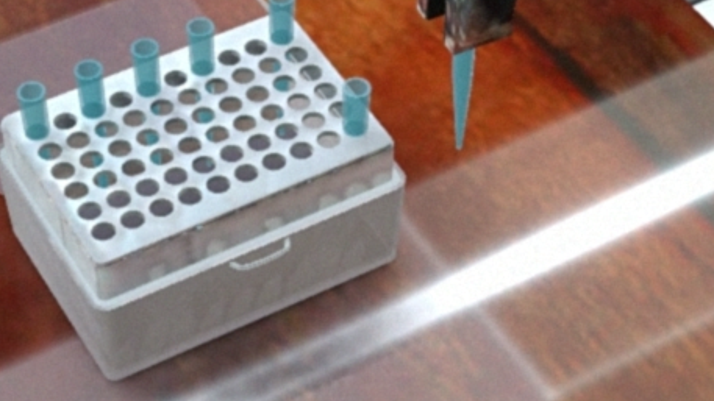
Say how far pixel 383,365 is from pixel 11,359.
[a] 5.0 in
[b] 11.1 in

[a]

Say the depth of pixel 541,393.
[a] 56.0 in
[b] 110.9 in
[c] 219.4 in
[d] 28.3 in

[d]

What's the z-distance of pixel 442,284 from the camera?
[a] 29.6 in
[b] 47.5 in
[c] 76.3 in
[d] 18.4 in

[a]

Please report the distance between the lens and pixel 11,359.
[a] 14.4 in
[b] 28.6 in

[b]

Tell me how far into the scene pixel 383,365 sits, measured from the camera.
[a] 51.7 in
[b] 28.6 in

[b]

